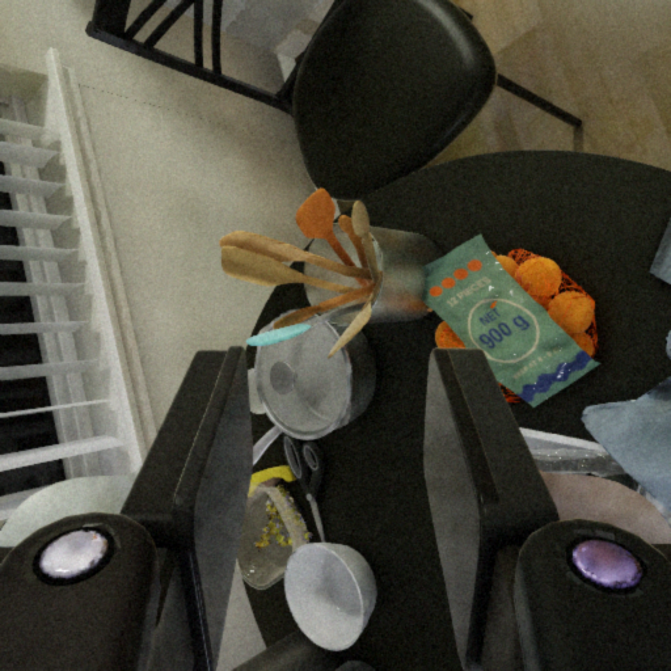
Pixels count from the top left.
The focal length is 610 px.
Now find how far the white bowl at (325, 600) is from the chair at (361, 67). Measure in cm.
104.0 cm.

How far does the chair at (361, 67) lie from the point of view of this shot? Measure in cm.
127.4 cm.

Is the turquoise cooking spoon at (286, 332) more distant from the camera than 170 cm? Answer yes or no.
No.

How do the white bowl at (325, 600) and the orange-brown spatula at (313, 227) compare, which is closer to the camera?
The orange-brown spatula.

Measure the orange-brown spatula at (313, 227) to the turquoise cooking spoon at (286, 332), straight line. Measure in cm.
13.7 cm.

Camera distance of the long wooden spoon at (362, 216)? Measure in cm.
69.5 cm.

how far away is the long wooden spoon at (362, 216) from pixel (346, 173)
Measure in cm.
65.4 cm.

Quick one: depth of pixel (188, 603)? Measure in cm.
5.7 cm.

